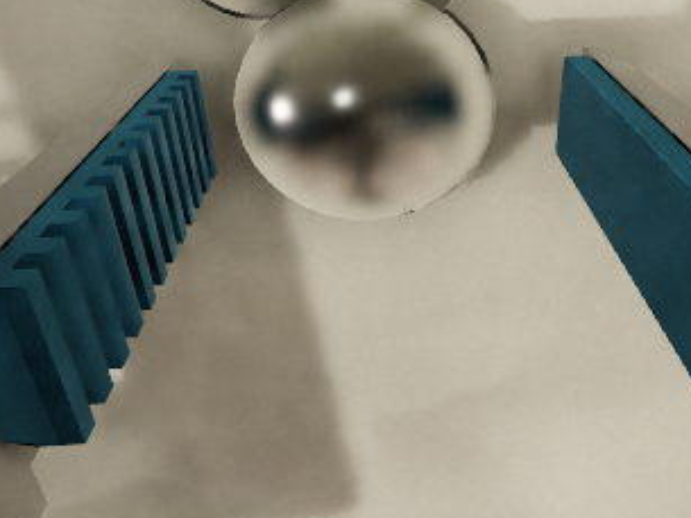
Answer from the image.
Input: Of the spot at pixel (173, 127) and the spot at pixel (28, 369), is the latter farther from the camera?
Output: no
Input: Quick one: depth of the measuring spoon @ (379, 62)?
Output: ~77 millimeters
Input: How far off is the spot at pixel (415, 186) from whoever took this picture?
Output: ~89 millimeters
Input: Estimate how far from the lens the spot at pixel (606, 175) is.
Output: ~68 millimeters
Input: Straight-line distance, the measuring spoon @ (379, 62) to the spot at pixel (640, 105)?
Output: ~33 millimeters
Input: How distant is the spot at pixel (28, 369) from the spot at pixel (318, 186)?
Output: ~46 millimeters
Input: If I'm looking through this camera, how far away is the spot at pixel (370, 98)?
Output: ~78 millimeters
